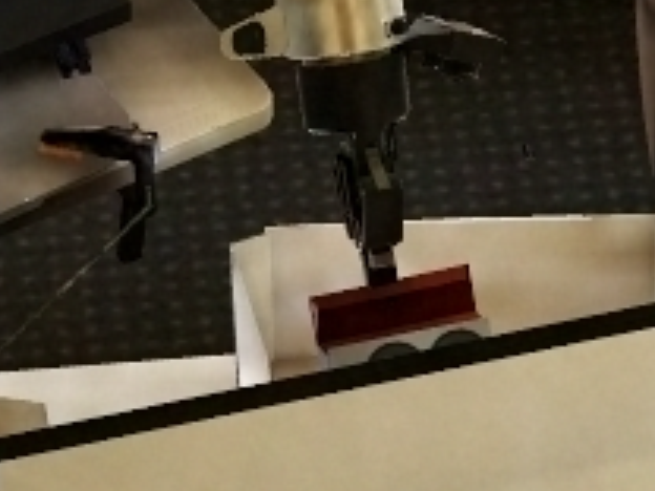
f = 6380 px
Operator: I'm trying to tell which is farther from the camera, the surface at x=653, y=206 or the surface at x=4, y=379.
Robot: The surface at x=653, y=206
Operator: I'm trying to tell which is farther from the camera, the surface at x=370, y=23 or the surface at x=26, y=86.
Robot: The surface at x=26, y=86
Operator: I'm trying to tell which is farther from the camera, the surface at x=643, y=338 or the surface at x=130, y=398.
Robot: The surface at x=130, y=398
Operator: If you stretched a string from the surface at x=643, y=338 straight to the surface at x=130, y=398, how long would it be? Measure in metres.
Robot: 0.80 meters
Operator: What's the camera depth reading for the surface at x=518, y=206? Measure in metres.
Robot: 6.32 meters
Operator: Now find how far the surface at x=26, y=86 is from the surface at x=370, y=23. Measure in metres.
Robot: 0.89 meters
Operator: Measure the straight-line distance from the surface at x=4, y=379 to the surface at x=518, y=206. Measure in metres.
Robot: 1.53 meters
